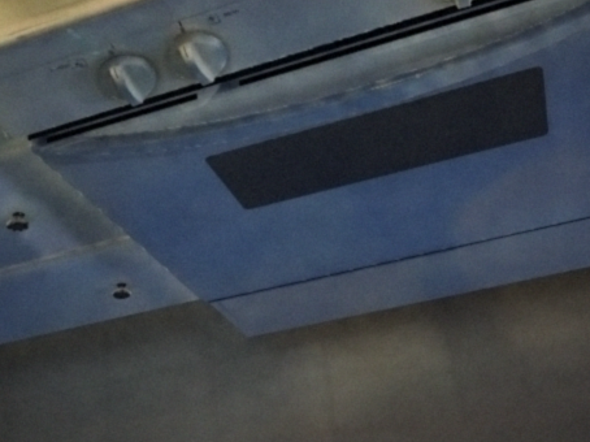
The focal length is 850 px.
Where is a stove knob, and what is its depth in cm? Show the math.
Position in the image: (112, 78)
Opposite edges: (102, 64), (151, 89)
Size in pixels = √((151 − 102)² + (89 − 64)²) = 55 px
True size ≈ 5.3 cm
Depth = focal length × true size ÷ size in pixels = 850 × 5.3 ÷ 55 = 81.9 cm
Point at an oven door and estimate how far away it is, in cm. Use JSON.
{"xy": [502, 102], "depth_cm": 94.5}
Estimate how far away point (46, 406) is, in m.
1.729
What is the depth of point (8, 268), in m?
1.380
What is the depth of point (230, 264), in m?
1.265
